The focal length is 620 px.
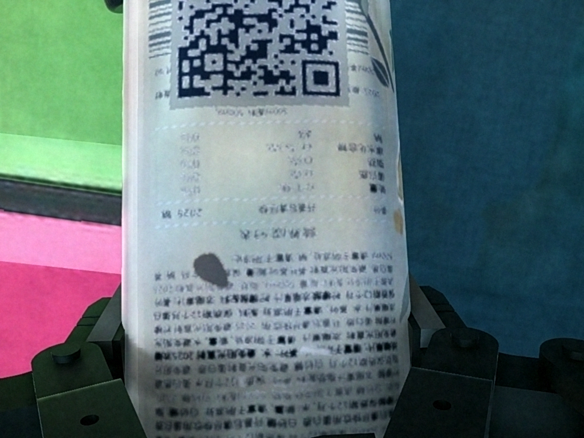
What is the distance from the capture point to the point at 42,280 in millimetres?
266

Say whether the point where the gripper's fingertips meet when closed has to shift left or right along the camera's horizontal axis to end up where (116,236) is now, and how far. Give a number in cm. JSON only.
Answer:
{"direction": "left", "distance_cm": 6.8}

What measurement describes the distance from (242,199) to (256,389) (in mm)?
35

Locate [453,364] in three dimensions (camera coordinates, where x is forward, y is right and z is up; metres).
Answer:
(0.106, 0.028, -0.025)

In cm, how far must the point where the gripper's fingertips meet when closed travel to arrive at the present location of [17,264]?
15.6

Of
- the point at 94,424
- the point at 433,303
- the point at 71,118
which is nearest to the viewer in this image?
the point at 94,424

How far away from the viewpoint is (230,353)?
11.3 centimetres

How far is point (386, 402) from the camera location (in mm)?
116

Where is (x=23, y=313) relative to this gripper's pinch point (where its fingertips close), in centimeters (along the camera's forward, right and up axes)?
(11.3, -11.1, -1.8)

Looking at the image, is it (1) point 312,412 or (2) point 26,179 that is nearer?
(1) point 312,412

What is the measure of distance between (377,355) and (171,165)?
5.3cm

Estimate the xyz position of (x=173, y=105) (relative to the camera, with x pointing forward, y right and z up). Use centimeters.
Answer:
(12.1, -2.3, 2.2)

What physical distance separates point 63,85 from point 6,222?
0.06 meters

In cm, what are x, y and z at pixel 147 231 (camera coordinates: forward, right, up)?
(12.0, -2.8, -0.2)

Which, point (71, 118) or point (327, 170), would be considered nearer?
point (327, 170)

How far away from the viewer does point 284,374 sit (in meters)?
0.11

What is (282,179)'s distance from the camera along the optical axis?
4.65 inches

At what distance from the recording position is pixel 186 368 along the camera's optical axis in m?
0.11

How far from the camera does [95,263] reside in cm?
26.4

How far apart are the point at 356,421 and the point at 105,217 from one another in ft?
0.58

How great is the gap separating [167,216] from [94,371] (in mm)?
31

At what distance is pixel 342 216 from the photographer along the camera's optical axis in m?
0.12

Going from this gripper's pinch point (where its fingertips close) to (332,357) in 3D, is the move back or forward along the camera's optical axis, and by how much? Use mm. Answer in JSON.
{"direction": "back", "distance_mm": 42}

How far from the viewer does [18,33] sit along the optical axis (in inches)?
9.67

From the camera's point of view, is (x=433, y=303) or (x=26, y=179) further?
(x=26, y=179)

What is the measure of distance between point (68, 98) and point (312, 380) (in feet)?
0.60

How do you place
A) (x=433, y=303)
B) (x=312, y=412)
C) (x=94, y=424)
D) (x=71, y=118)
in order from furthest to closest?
1. (x=71, y=118)
2. (x=433, y=303)
3. (x=312, y=412)
4. (x=94, y=424)
